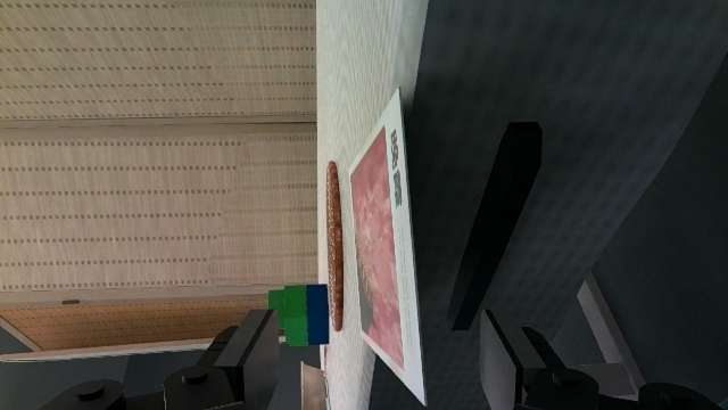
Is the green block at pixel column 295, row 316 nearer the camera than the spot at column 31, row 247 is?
yes
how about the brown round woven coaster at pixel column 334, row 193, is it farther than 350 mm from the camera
yes
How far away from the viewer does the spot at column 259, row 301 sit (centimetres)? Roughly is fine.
169 cm
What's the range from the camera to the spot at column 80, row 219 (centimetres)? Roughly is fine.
152 cm
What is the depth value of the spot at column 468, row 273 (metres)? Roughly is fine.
0.23 m
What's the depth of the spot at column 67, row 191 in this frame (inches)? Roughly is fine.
59 in
